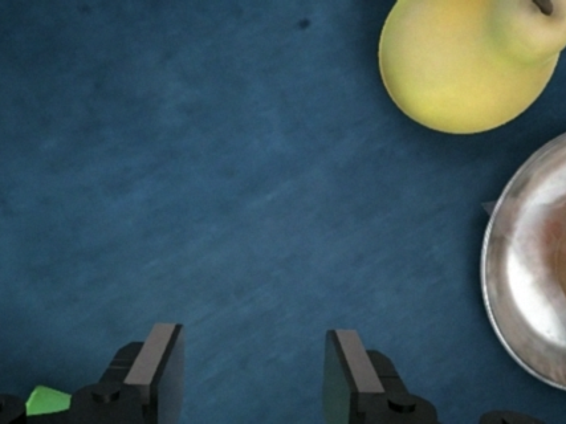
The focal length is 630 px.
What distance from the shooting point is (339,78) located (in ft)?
0.983

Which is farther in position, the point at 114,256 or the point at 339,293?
the point at 339,293

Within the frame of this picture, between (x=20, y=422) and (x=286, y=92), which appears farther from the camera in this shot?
(x=286, y=92)

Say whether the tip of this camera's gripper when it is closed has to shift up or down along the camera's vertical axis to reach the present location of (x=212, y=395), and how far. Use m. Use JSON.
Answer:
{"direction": "down", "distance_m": 0.050}

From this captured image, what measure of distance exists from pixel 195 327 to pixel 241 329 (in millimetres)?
22

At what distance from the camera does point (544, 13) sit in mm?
222

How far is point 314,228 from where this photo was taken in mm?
306

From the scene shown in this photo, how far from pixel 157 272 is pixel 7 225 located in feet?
0.229

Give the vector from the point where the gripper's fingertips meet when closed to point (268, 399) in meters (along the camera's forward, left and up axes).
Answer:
(0.160, 0.000, -0.054)

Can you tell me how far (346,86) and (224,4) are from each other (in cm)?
6.8

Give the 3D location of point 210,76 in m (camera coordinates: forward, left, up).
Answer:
(0.289, 0.033, 0.062)

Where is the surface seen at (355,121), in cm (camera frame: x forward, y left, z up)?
(30.3, -3.5, 4.3)

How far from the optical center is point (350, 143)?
0.304 meters

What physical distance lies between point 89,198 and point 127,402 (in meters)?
0.192

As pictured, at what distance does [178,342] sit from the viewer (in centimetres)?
14.4

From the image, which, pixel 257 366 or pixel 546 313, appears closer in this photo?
pixel 257 366

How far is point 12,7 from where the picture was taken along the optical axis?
27.1 cm

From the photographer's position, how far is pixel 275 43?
29.3cm

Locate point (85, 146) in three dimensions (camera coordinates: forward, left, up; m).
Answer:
(0.283, 0.089, 0.030)

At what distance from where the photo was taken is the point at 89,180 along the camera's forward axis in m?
0.285

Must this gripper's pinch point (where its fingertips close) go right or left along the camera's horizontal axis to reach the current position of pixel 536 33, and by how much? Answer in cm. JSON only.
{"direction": "right", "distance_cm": 9.5}

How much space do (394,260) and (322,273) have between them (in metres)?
0.037

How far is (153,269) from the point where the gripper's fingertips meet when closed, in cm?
15.4

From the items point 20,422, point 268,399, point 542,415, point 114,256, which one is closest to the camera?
point 20,422

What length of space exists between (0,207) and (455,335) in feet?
0.748

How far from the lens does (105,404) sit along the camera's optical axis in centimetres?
10.7

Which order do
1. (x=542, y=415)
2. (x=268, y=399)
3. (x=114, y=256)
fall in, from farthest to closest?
(x=542, y=415) > (x=268, y=399) > (x=114, y=256)
